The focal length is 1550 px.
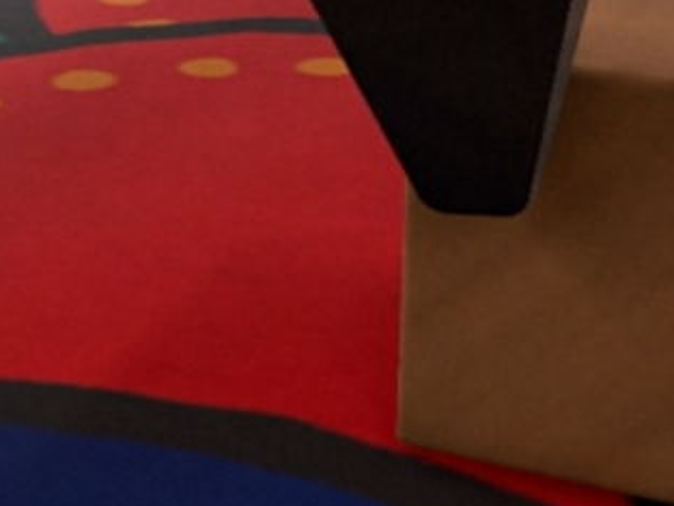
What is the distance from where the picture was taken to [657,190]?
0.523ft

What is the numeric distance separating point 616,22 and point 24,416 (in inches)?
3.33

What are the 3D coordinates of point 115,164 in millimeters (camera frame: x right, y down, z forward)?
(-37, -15, 265)

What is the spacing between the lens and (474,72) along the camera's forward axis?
0.456 ft

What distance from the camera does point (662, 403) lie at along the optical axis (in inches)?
6.66

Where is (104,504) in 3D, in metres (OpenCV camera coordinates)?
(-0.026, 0.028, 0.174)

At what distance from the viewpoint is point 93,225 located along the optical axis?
0.242 m

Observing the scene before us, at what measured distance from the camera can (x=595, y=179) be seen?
162 millimetres

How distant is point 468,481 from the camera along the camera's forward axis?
18.0 cm

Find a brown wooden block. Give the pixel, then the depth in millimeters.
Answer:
(608,334), 168 millimeters

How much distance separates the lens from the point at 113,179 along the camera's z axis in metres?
0.259

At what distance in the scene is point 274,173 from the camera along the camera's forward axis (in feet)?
0.860
